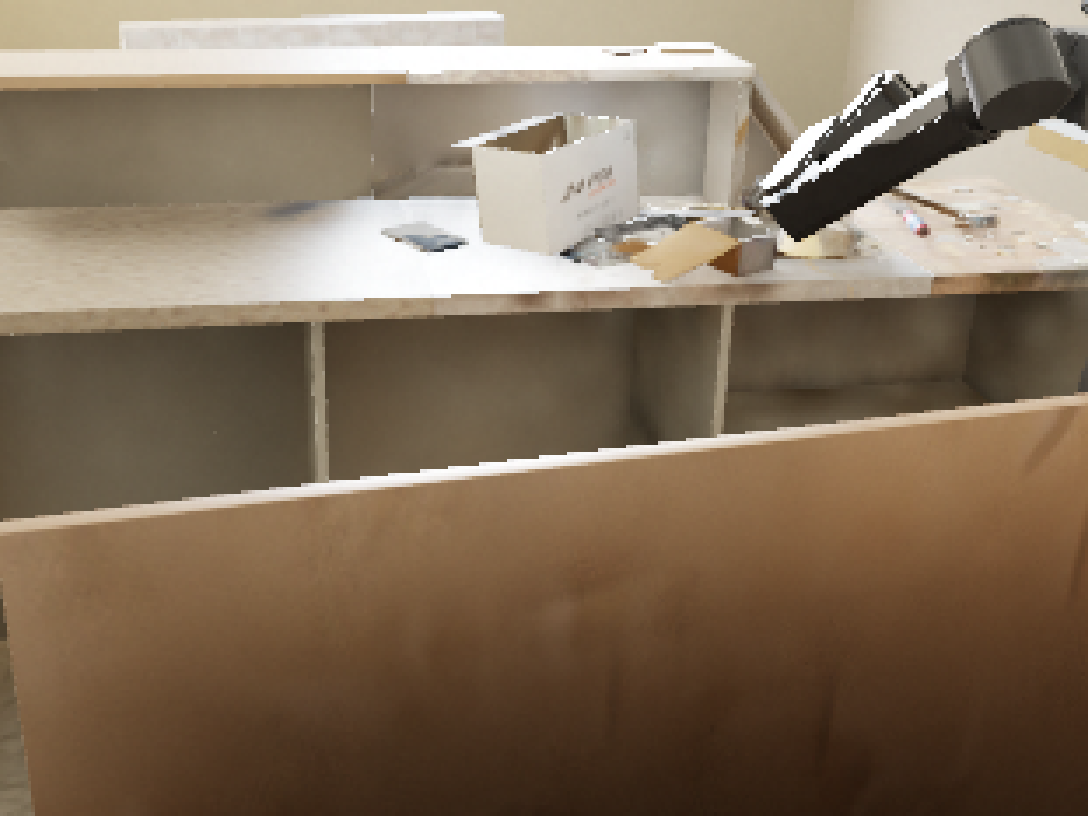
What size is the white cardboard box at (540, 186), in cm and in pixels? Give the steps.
Real size ≈ 30.4 cm
Opposite edges: (476, 204), (636, 161)
Size in pixels = √((636 - 476)² + (204 - 161)²) = 166 px
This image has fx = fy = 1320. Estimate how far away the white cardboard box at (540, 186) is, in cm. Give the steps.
Depth = focal length × real size / size in pixels = 1320 × 30.4 / 166 = 241.7 cm
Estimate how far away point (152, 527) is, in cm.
89.6
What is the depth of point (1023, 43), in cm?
172.7
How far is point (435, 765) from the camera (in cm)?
103.9
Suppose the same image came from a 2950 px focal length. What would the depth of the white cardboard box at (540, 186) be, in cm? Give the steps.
Depth = focal length × real size / size in pixels = 2950 × 30.4 / 166 = 540.2 cm
